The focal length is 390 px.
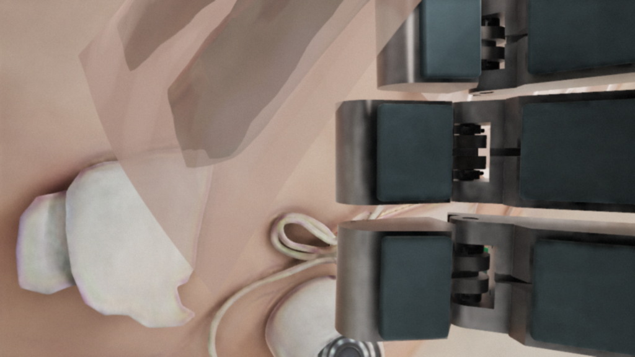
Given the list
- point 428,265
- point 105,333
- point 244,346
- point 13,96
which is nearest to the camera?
point 428,265

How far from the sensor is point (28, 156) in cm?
19.5

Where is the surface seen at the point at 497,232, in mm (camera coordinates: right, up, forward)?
(43, -13, 93)

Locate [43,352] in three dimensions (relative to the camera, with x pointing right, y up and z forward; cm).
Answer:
(-17.1, -10.9, 24.5)

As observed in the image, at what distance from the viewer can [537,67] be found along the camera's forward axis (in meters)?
0.097

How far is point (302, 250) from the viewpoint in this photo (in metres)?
0.300

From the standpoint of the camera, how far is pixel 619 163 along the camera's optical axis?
0.083 meters

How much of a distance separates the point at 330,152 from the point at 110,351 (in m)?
0.204

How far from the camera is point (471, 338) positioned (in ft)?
1.448

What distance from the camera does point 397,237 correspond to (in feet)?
0.274

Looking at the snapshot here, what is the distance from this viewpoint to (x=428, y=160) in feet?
0.297

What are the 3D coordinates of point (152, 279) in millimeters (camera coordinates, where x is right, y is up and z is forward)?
(-93, -57, 220)

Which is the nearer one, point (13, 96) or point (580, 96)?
point (580, 96)

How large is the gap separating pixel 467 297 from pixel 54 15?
202mm

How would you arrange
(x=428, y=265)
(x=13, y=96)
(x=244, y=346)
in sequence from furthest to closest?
1. (x=244, y=346)
2. (x=13, y=96)
3. (x=428, y=265)

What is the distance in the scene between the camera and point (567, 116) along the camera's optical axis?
0.284 ft

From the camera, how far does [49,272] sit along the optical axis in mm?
185

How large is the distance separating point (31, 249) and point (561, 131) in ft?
0.696

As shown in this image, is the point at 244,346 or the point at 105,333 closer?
the point at 105,333

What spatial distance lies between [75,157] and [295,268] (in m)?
0.168

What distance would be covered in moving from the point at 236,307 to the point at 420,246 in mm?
254

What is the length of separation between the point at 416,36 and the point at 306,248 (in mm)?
225

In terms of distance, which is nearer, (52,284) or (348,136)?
(348,136)
